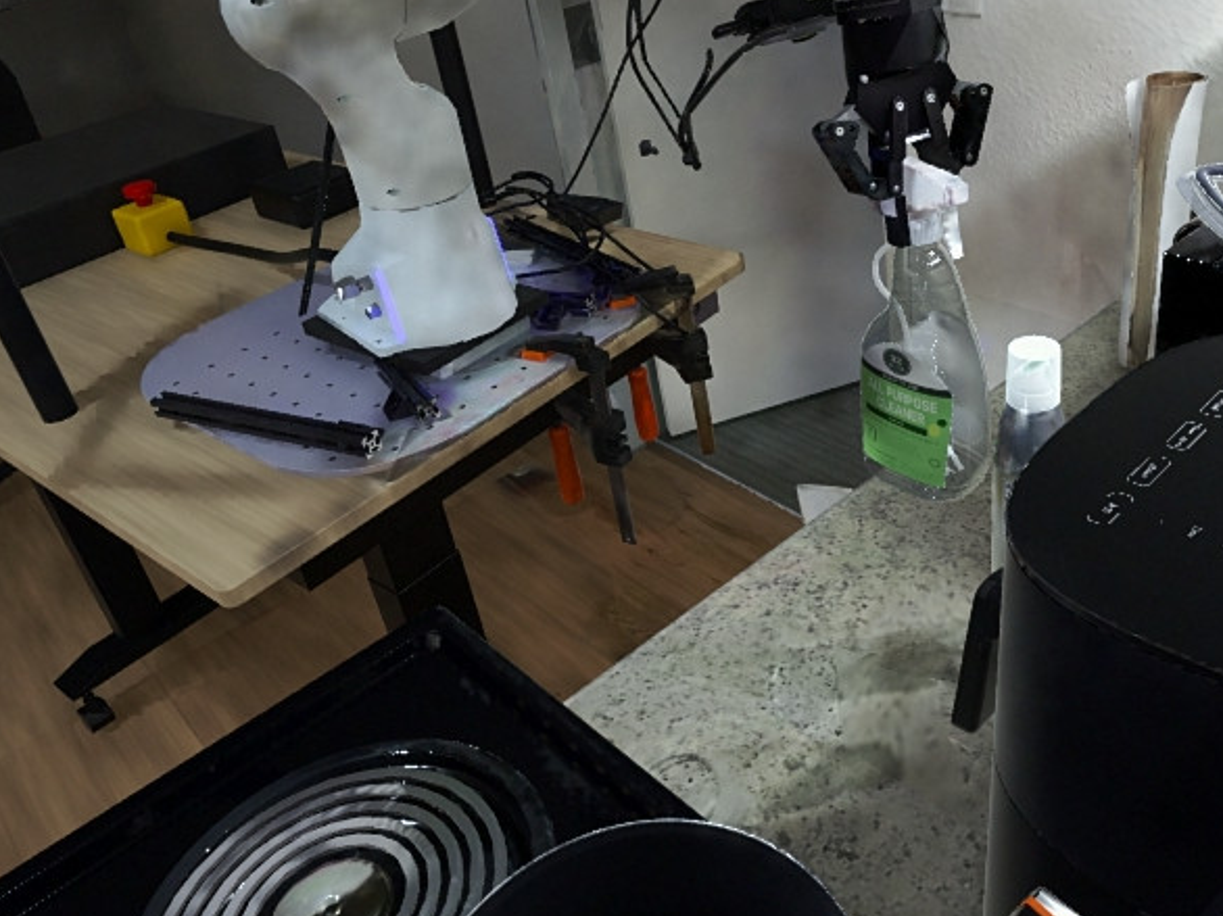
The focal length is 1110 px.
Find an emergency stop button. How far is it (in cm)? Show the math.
Pixel: (151, 218)
Opposite edges: (135, 181), (166, 252)
Size in the image = √((166 - 135)² + (252 - 181)²) = 77 px
Real size ≈ 9.9 cm
Distance from the camera = focal length × real size / size in the image = 1110 × 9.9 / 77 = 142.7 cm
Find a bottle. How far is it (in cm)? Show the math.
Pixel: (1042, 384)
Opposite edges: (1033, 335), (1033, 410)
Size in the image = 410 - 335 = 75 px
Real size ≈ 5.0 cm
Distance from the camera = focal length × real size / size in the image = 1110 × 5.0 / 75 = 74.0 cm
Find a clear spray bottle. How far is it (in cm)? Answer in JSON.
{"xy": [952, 439], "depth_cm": 85.7}
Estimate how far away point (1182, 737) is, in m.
0.39
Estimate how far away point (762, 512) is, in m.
2.38
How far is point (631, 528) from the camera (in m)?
1.21
